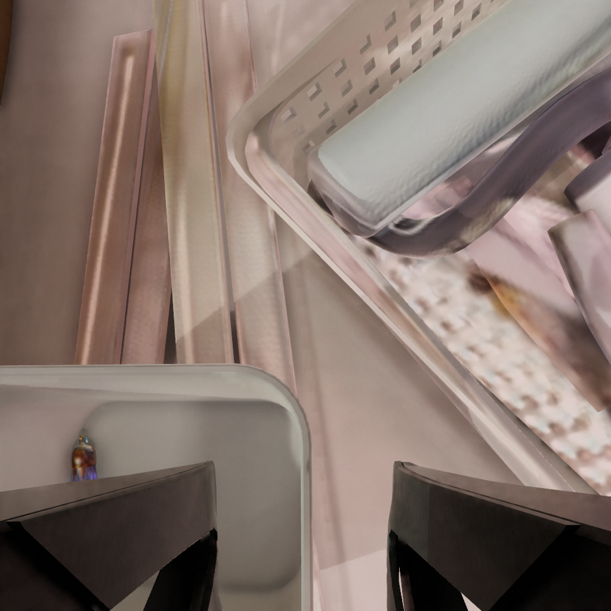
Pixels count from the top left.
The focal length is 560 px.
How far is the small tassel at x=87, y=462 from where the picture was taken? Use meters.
0.181m from the camera.
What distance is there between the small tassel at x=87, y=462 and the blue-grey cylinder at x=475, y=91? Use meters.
They're about 0.165m apart.
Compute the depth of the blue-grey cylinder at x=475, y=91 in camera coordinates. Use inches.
Its depth is about 6.3in.
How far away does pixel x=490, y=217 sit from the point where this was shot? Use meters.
0.174m.
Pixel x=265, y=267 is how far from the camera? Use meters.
Looks like 0.198m.
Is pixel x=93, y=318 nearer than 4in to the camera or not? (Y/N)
N
